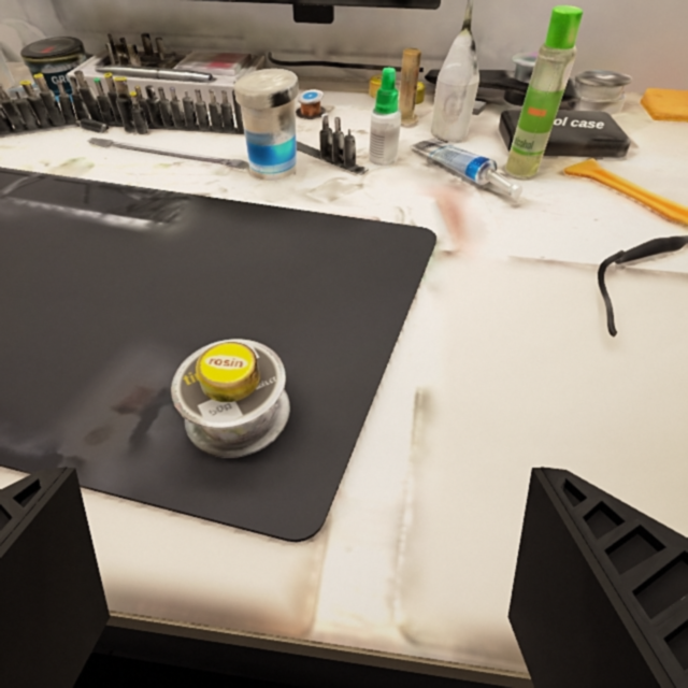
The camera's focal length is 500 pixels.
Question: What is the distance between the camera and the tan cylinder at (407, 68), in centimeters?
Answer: ~49.8 centimeters.

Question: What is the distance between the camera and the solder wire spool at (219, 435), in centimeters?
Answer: ~25.9 centimeters.

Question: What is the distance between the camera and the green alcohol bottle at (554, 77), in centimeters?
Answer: ~39.7 centimeters.

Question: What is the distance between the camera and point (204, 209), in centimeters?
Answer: ~42.0 centimeters.

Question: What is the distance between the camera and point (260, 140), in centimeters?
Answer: ~43.0 centimeters.

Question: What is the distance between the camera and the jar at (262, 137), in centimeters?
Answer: ~42.7 centimeters.

